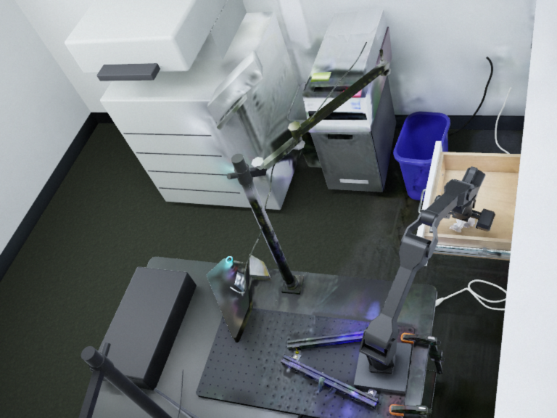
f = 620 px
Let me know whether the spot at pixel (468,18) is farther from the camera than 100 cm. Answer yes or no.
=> Yes.
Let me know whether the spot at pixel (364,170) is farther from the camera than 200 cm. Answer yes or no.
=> Yes.
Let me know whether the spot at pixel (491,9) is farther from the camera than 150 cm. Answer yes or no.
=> Yes.
